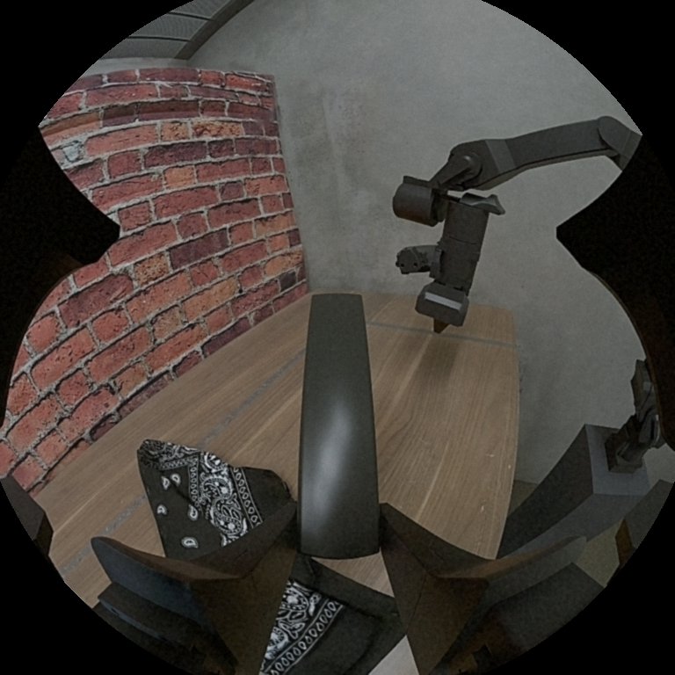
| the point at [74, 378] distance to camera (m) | 0.330 |
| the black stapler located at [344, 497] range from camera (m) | 0.077 |
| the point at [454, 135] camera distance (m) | 0.488 |
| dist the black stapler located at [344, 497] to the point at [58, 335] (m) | 0.618 |
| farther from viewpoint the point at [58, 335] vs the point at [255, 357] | point at [255, 357] |
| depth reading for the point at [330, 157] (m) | 0.713 |
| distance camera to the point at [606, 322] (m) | 0.456 |
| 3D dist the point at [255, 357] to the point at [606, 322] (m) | 1.048 |
